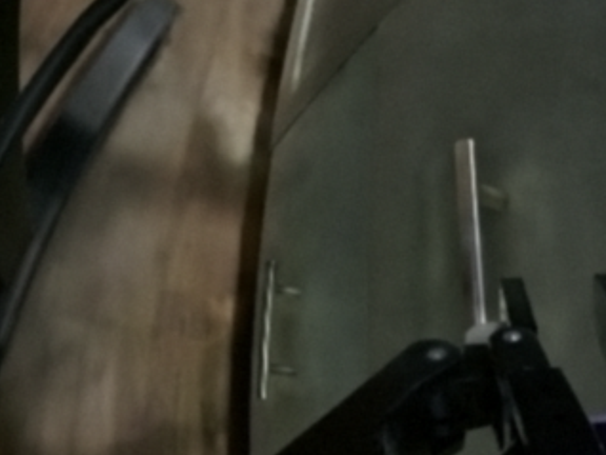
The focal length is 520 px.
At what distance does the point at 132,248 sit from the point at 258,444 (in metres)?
0.333

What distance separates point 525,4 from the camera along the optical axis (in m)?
0.293

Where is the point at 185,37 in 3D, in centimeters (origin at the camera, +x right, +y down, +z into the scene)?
(-22.6, -33.1, 89.6)

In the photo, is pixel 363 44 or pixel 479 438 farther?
pixel 363 44

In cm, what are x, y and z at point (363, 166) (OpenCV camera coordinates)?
(5.2, -5.3, 45.4)

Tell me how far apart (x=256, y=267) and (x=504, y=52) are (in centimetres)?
57.2

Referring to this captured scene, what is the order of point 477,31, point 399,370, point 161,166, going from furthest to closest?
point 161,166 > point 477,31 > point 399,370

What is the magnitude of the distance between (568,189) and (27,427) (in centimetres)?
67.5

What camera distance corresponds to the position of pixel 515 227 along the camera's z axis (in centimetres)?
26.0

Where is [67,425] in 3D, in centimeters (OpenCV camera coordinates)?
(-32.4, 24.7, 61.8)

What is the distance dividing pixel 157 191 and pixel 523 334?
0.730 m

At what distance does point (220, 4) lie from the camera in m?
0.952

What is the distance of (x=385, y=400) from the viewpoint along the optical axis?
10.0 centimetres

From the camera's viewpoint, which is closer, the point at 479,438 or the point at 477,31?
the point at 479,438

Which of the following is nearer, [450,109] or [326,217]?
[450,109]

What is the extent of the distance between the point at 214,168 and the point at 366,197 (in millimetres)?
456

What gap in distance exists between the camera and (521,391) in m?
0.086

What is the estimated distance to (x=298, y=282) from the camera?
21.12 inches

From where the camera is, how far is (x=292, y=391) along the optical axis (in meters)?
0.497

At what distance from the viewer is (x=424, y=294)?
32.5 centimetres

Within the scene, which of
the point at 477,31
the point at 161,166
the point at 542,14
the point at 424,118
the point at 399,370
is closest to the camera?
the point at 399,370

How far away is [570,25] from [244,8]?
833mm

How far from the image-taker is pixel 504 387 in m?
0.096
